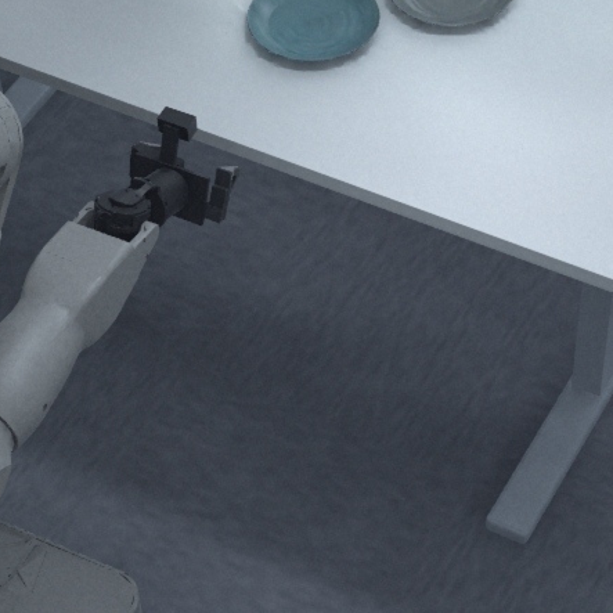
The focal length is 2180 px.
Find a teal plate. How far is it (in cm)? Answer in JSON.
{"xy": [313, 24], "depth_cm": 304.1}
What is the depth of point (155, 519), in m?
3.433
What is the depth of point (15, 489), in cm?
349.2
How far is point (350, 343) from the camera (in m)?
3.638
